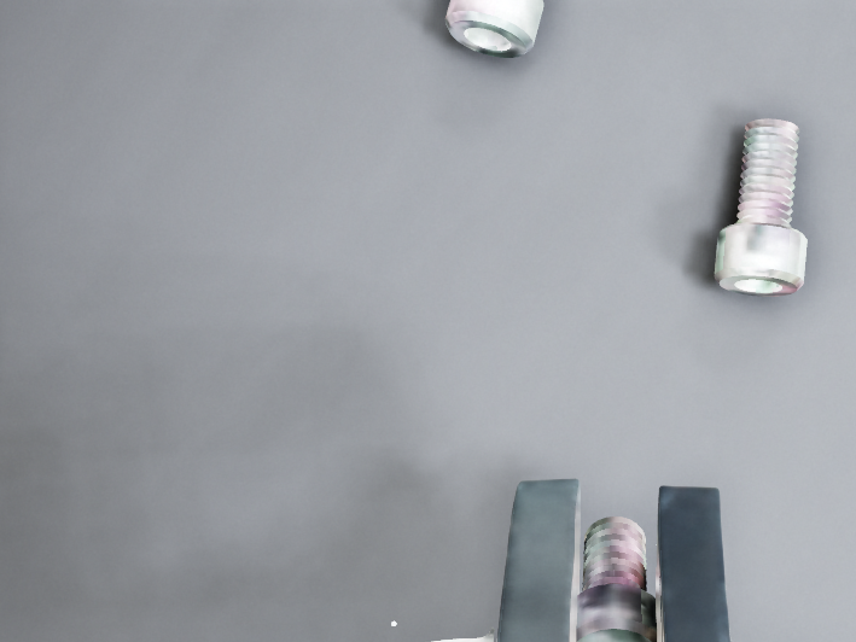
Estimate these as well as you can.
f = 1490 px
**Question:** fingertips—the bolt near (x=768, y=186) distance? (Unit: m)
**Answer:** 0.063 metres.

